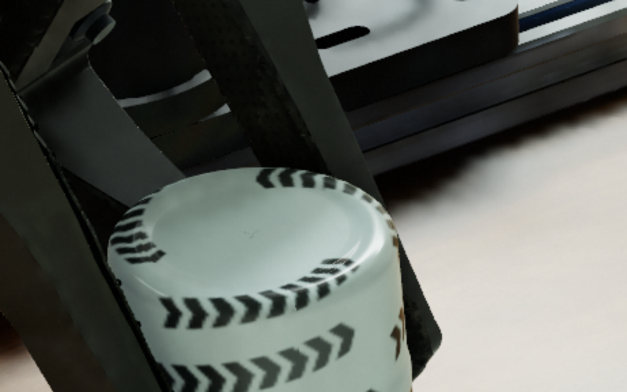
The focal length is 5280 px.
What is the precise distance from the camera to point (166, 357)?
55.5cm

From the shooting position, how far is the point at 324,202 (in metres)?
0.57

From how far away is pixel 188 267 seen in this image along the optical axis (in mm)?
557

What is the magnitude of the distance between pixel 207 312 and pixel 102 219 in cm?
5.5

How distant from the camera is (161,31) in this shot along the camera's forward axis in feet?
3.79

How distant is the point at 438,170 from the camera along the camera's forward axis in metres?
1.21

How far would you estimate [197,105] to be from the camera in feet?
3.82

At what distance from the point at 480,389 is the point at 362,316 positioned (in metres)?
0.57

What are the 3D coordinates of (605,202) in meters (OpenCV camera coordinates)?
(0.066, 0.001, 1.195)

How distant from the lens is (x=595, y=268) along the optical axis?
116.7cm

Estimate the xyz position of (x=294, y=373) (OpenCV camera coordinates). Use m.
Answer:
(-0.002, 0.019, 0.554)

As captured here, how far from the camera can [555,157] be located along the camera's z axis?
121.6cm

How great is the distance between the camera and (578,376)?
3.686 ft

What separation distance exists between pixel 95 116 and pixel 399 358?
0.07 meters

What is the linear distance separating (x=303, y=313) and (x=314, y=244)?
0.01 metres

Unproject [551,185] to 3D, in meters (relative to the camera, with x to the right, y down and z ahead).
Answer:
(0.054, -0.002, 1.203)
